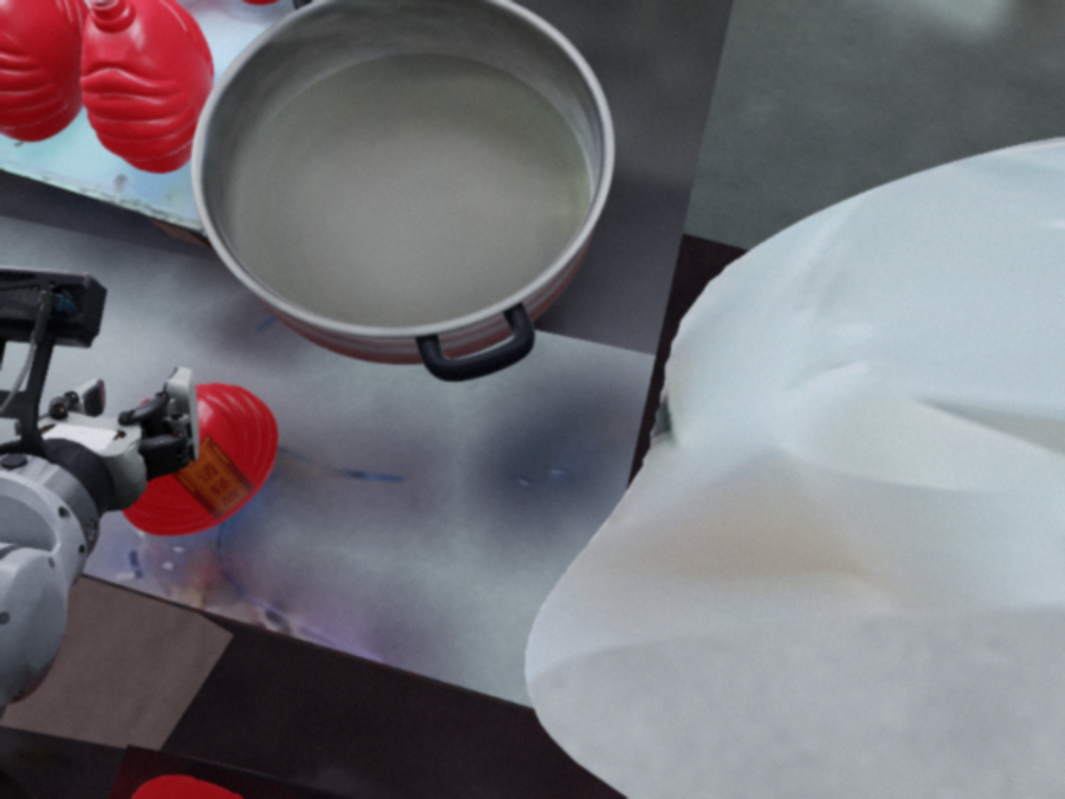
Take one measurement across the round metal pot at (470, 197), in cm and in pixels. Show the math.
Actual size ~ 31.5 cm
Edges: (198, 122), (597, 220)
Apparent size = sqrt((597 - 198)**2 + (220 - 122)**2) = 411 px
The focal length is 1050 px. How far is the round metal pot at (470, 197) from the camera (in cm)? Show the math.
Depth = focal length * actual size / apparent size = 1050 * 31.5 / 411 = 80.5 cm
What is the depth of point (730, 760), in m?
0.657
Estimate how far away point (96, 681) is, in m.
1.230
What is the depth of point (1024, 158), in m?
0.846
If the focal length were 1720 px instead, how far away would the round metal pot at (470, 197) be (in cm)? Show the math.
Depth = focal length * actual size / apparent size = 1720 * 31.5 / 411 = 131.8 cm
